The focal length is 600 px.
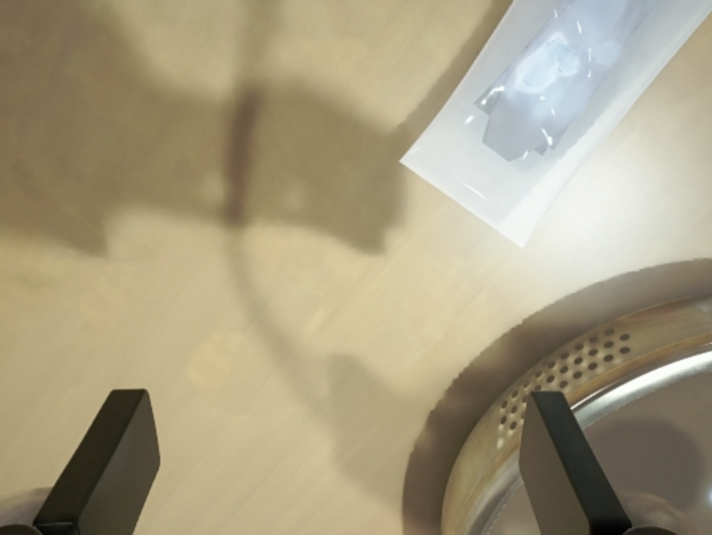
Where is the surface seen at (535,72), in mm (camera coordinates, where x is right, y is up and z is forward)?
(47, 51, 157)

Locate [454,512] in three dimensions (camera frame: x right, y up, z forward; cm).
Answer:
(3.6, -9.0, 21.9)

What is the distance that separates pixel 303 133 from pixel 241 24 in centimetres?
3.5

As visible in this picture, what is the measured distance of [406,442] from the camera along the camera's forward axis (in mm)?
226

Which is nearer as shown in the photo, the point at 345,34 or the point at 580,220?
the point at 345,34

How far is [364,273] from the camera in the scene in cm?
19.9

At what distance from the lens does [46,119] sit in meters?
0.178

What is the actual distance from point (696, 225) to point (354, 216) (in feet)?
0.364

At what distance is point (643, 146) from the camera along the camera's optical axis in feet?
0.603

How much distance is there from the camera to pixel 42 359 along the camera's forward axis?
0.211 metres

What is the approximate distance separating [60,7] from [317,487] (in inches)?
7.32

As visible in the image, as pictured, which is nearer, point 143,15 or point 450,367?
point 143,15

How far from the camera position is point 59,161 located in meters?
0.183

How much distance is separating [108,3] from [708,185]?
18.8 centimetres

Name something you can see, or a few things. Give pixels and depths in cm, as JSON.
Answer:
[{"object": "long white package", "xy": [512, 109], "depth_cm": 16.1}]

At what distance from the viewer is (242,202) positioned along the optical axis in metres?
0.189

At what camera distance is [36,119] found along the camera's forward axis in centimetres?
17.8

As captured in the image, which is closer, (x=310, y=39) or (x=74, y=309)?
(x=310, y=39)
